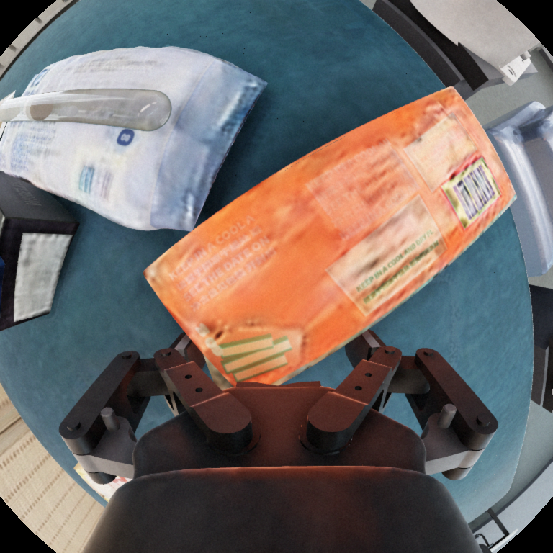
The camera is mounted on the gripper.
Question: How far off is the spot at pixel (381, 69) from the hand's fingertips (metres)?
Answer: around 0.229 meters

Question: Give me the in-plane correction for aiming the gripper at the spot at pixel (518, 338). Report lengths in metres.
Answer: 0.271 meters to the right, 0.037 meters down

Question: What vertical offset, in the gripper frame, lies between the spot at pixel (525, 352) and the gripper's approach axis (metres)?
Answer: 0.059 meters down

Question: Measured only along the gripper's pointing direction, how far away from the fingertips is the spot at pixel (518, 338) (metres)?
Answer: around 0.012 meters

